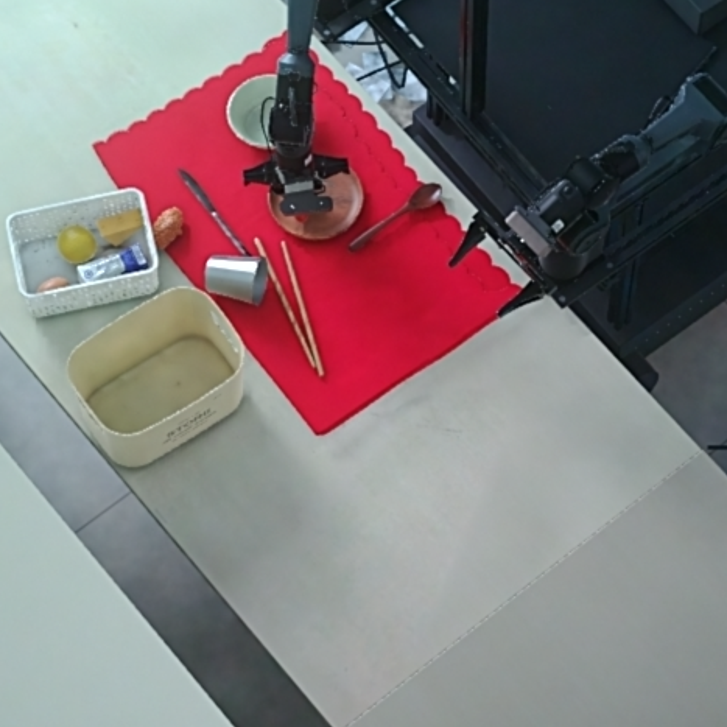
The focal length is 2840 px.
**Question:** what is distance of the yellow lemon @ (75, 246) to the camera
**Answer:** That's 4.37 m.

**Question:** How far off is the surface at (592, 561) from whoever took this picture?
**Answer:** 4.19 m.

**Question:** Camera distance of the silver metal cup @ (254, 277)?
**Answer:** It's 4.39 m away.

**Question:** how far away is the cream bin @ (167, 393) from the camera in this shot
**Answer:** About 4.32 m.

**Question:** How far is the cream bin @ (167, 393) located from the surface at (72, 212)?
**Answer:** Around 0.32 m.

**Question:** Which sits further from the lens, the surface at (721, 298) or the surface at (567, 365)?
**Answer:** My answer is the surface at (721, 298).

**Question:** How far does the surface at (53, 143) lie from the point of view of this shot?
**Answer:** 4.51 m or so.

